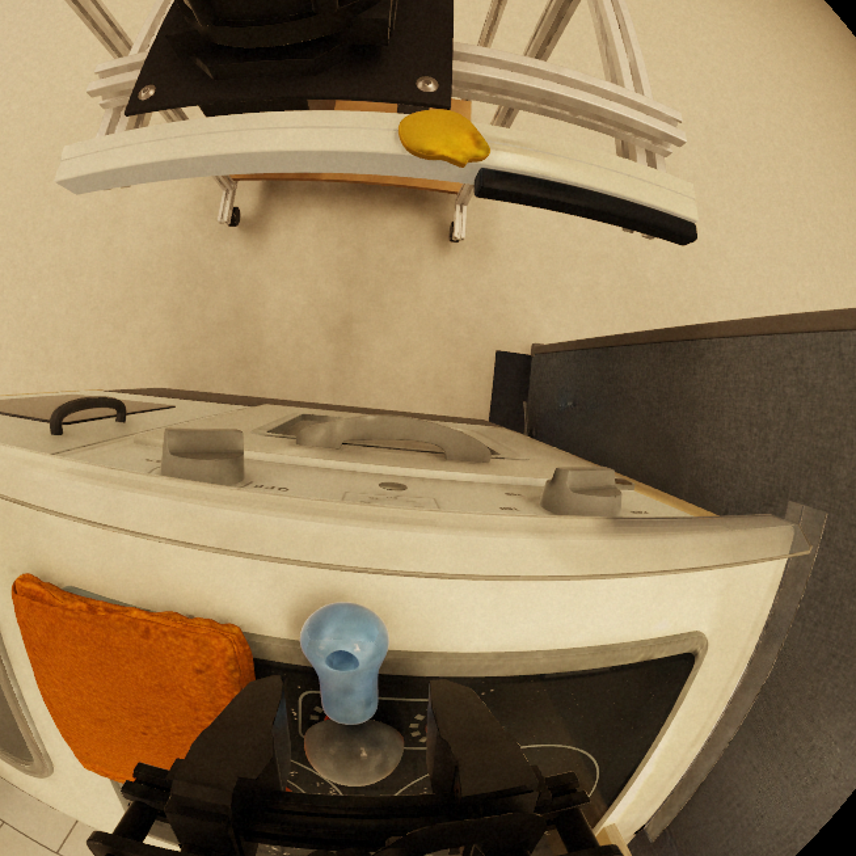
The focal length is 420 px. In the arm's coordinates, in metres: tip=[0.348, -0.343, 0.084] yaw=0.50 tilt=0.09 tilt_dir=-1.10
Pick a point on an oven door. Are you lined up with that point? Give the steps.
Oven door: pixel (308, 445)
Going straight down, the gripper lands at: (359, 701)
Offset right in the image ≈ -0.038 m
Offset up in the image ≈ 0.052 m
Image right, in the arm's axes = (cos(yaw), sin(yaw)) = (cos(0.50), sin(0.50)) = (0.878, 0.479)
Image up, in the arm's axes = (-sin(yaw), cos(yaw)) = (-0.479, 0.878)
Move = offset right × image right + offset up × image up = -0.038 × (0.878, 0.479) + 0.052 × (-0.479, 0.878) = (-0.058, 0.027) m
Goal = tip + move = (0.348, -0.343) + (-0.058, 0.027) = (0.290, -0.316) m
Length of the move = √((-0.058)² + 0.027²) = 0.064 m
Lined up (within 0.02 m)? 0.064 ≥ 0.02, so no
